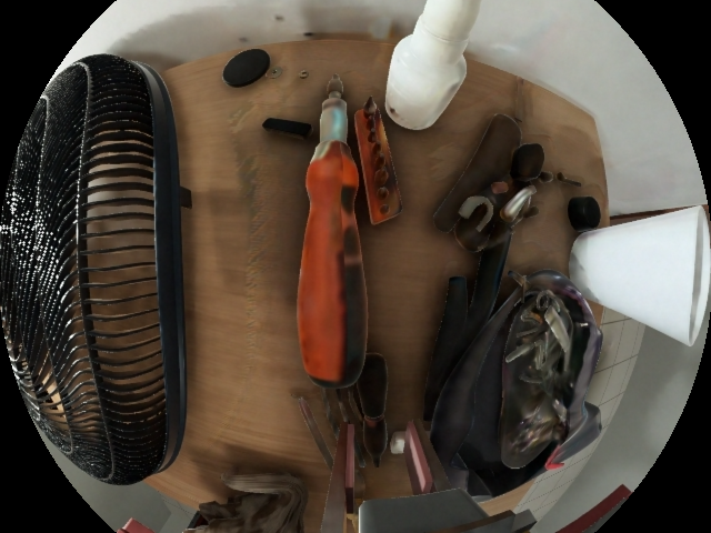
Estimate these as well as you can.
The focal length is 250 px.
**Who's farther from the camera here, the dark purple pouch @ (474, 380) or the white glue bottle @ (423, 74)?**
dark purple pouch

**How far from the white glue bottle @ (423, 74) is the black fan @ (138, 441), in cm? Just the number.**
27.6

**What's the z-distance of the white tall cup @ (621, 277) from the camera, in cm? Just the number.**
8.7

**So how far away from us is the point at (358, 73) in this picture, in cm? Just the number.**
13.6

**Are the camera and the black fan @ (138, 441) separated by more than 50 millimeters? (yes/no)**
yes

